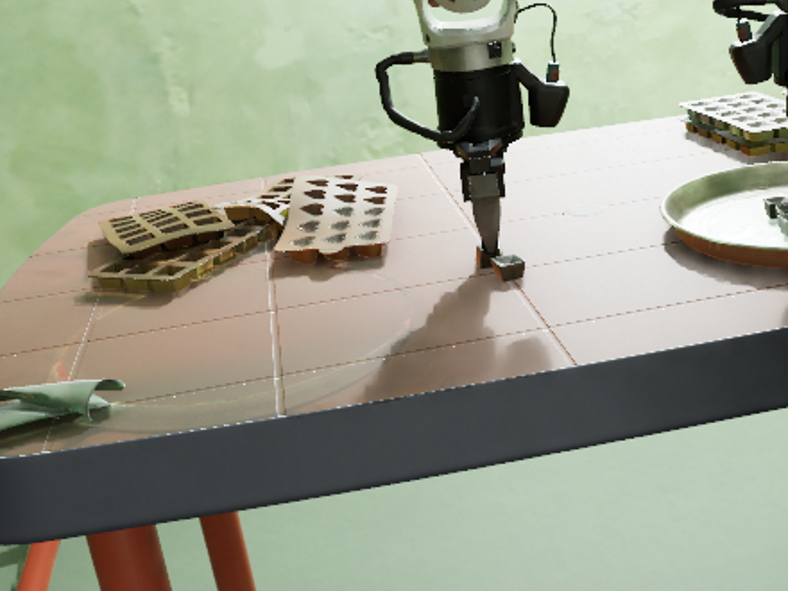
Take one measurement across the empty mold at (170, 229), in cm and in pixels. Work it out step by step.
True size ≈ 12.2 cm
Edge pixels: (109, 242), (225, 218)
Size in the image = √((225 - 109)² + (242 - 218)²) = 118 px
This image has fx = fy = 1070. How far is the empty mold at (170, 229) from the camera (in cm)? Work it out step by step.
Depth = focal length · true size / size in the image = 1070 · 12.2 / 118 = 110.6 cm
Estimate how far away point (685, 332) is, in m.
0.824
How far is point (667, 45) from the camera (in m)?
2.610
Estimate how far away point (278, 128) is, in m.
2.446
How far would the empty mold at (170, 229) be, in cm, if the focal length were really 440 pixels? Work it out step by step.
Depth = focal length · true size / size in the image = 440 · 12.2 / 118 = 45.5 cm
